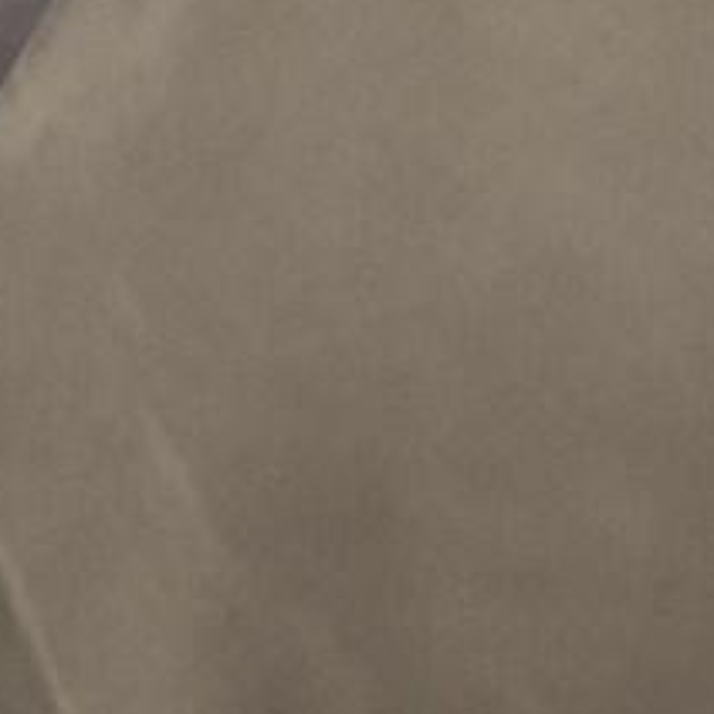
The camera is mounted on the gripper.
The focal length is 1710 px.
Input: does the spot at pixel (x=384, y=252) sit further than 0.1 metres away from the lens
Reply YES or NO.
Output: YES.
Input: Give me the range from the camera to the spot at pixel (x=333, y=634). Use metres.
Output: 0.191 metres.
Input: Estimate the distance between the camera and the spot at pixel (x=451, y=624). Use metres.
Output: 0.178 metres.
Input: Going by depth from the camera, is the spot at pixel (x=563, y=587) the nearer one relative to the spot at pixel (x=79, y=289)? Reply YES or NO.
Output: YES.
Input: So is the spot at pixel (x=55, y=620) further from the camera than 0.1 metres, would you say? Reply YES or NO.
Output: YES.
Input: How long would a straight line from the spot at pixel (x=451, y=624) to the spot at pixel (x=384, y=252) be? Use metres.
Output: 0.049 metres.
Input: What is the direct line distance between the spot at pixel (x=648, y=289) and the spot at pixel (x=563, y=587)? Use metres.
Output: 0.031 metres.
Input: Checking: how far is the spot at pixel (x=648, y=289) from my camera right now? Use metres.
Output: 0.172 metres.
